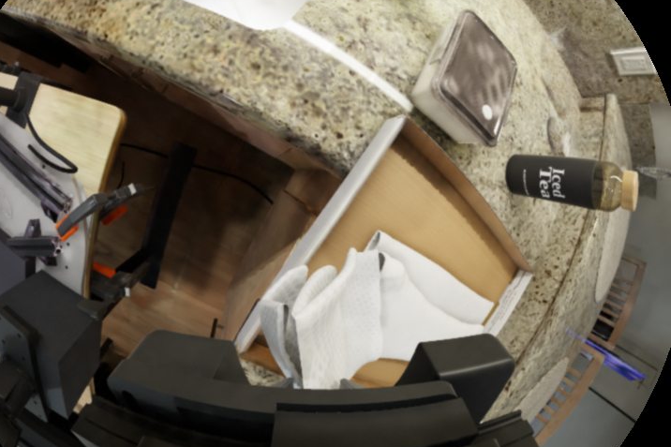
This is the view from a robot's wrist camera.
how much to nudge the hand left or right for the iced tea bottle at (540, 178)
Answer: 328 millimetres to the right.
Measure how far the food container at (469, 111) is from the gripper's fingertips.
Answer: 294 millimetres.
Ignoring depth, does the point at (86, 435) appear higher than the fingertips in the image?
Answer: No.
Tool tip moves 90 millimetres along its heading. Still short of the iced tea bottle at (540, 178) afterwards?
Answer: Yes.
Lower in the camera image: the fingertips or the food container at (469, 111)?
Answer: The fingertips.
